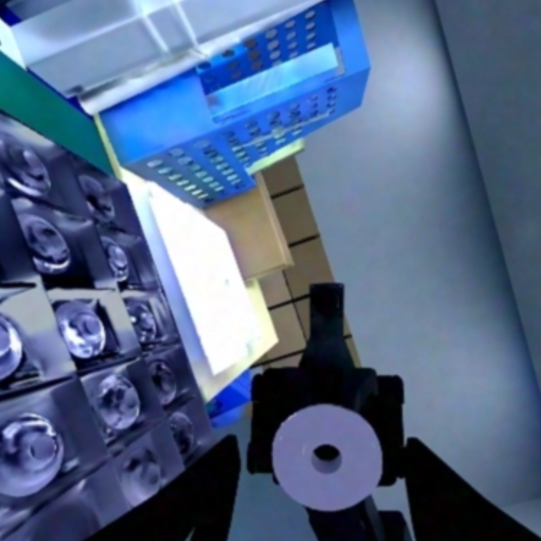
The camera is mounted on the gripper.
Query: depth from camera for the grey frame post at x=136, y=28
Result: 0.35 meters.
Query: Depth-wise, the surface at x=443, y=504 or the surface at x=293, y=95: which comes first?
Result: The surface at x=443, y=504.
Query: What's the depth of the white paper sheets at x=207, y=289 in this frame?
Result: 0.44 meters.
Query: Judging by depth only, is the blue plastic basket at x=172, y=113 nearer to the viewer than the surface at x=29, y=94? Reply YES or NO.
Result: NO.
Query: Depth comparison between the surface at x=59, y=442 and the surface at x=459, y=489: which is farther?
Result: The surface at x=59, y=442.
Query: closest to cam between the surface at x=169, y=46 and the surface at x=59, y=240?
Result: The surface at x=59, y=240.
